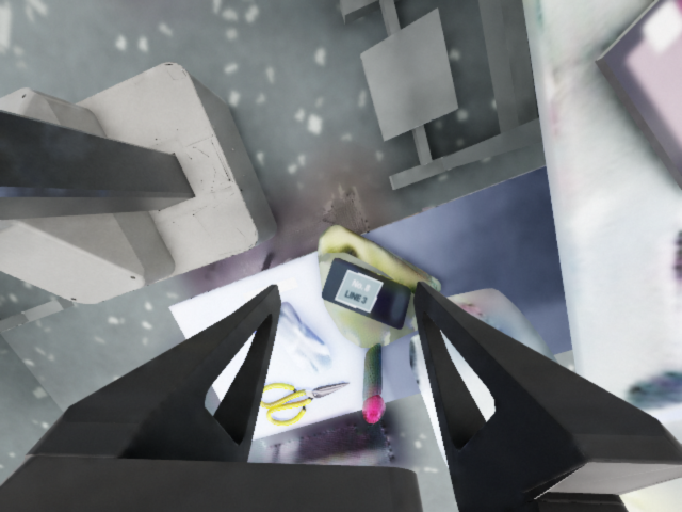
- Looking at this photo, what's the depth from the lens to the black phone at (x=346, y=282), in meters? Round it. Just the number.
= 0.38
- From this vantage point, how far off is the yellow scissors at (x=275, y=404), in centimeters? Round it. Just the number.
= 46
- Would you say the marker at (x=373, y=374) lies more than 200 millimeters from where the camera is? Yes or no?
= yes
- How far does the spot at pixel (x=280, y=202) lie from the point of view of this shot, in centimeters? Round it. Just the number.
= 86
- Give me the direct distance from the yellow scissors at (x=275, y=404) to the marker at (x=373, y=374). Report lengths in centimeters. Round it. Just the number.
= 21
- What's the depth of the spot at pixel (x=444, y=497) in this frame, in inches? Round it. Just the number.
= 49
